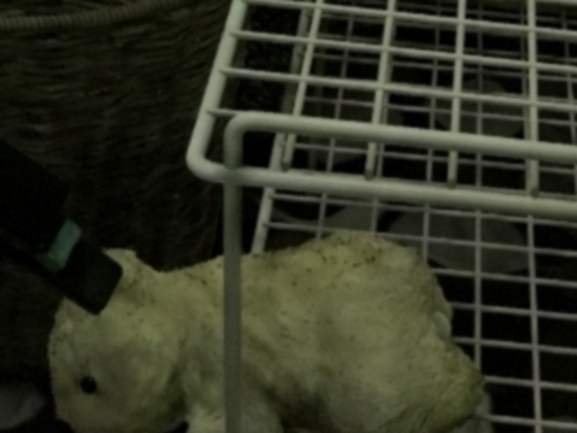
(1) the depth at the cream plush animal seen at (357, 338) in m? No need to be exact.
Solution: The cream plush animal seen at (357, 338) appears at a camera distance of 0.67 metres.
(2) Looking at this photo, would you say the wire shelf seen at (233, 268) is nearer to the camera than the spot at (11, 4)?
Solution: yep
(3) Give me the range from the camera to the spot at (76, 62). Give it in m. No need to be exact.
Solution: The camera is separated from the spot at (76, 62) by 0.80 metres.
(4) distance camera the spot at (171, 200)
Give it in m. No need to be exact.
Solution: The camera sees the spot at (171, 200) at a depth of 0.91 metres.
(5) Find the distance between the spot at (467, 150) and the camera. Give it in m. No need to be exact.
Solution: The distance between the lens and the spot at (467, 150) is 0.52 metres.
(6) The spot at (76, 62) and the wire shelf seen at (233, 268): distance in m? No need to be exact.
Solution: The spot at (76, 62) and the wire shelf seen at (233, 268) are 0.27 metres apart.
